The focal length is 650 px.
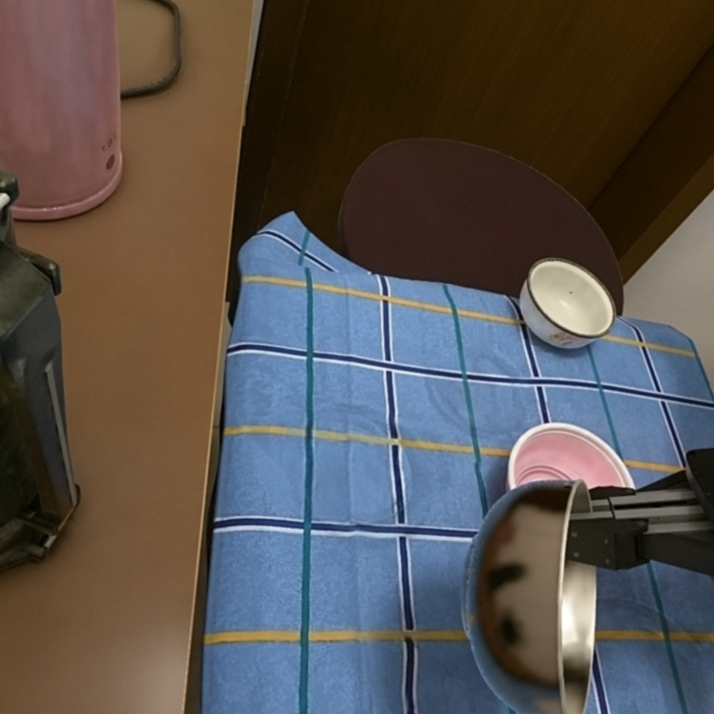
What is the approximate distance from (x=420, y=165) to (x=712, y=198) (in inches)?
27.95

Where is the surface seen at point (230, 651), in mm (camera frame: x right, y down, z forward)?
(-86, 201, 442)

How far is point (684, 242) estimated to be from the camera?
1.417 metres

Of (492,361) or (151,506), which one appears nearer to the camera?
(151,506)

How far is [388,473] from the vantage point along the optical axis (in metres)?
0.553

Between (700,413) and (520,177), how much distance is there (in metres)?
0.522

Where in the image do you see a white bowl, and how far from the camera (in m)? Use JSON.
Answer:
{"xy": [546, 305], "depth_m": 0.727}

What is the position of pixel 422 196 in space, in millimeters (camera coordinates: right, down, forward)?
(99, -240, 963)

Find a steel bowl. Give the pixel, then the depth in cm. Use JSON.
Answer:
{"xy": [523, 585], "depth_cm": 30.2}

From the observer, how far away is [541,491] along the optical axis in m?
0.339

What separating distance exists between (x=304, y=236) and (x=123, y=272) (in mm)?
236

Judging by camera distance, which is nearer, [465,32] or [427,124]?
[465,32]

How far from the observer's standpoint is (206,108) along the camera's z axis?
2.216ft

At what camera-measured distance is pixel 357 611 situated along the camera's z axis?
1.575 ft

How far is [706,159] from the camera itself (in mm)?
1226

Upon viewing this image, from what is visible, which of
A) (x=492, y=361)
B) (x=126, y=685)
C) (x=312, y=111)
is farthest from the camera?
(x=312, y=111)

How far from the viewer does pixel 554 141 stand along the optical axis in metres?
1.442

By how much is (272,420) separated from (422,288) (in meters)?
0.241

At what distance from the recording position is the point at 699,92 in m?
1.274
